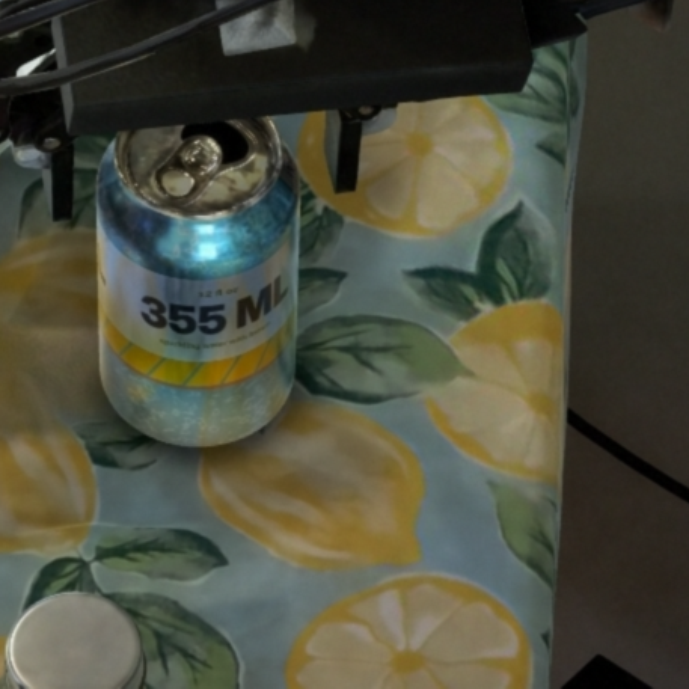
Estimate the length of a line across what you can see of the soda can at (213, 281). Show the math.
Physical size ~ 6.6 cm
Edges: (97, 281), (298, 281)
Size in pixels = 298 - 97 = 201 px
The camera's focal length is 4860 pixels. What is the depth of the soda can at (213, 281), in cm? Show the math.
Distance = focal length * physical size / size in pixels = 4860 * 6.6 / 201 = 159.6 cm
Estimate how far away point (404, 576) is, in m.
1.60
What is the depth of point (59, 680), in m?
1.45
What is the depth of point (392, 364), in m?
1.66
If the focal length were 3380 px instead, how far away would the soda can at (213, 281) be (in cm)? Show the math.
Distance = focal length * physical size / size in pixels = 3380 * 6.6 / 201 = 111.0 cm
